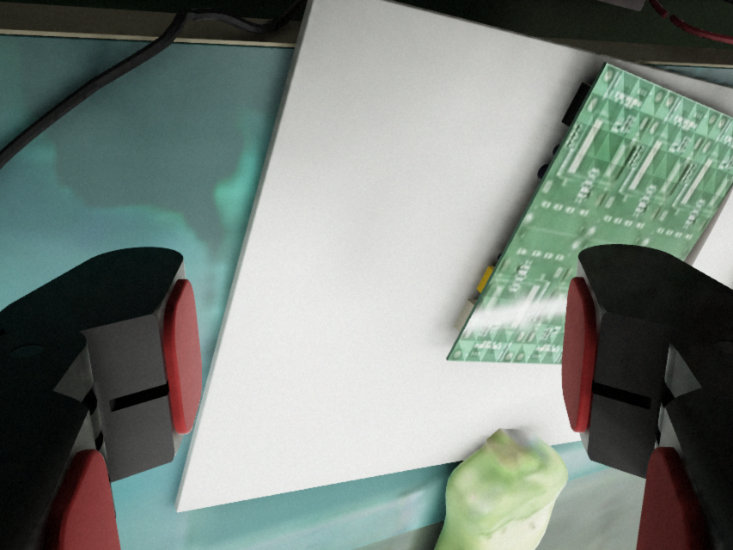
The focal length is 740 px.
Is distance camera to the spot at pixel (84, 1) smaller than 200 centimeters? yes
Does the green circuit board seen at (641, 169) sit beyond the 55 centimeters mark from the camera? no
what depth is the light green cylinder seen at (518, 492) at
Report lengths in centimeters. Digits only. 39.7
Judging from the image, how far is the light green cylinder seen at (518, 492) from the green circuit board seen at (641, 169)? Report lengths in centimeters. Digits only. 18.3
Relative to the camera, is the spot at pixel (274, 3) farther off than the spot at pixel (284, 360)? yes
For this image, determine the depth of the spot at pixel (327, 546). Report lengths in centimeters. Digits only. 41.4
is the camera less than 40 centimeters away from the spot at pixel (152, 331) yes
